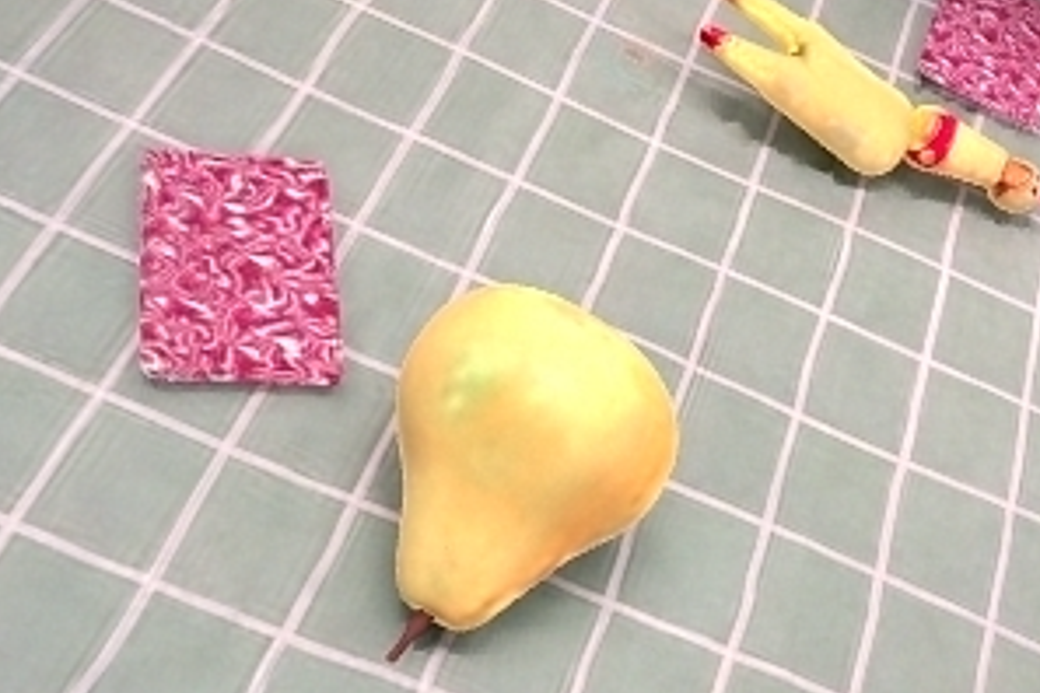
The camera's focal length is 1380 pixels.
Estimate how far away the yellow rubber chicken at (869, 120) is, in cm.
49.2
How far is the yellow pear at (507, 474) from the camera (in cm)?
35.8
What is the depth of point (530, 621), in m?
0.382
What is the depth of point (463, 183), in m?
0.460
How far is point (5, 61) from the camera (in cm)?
43.0
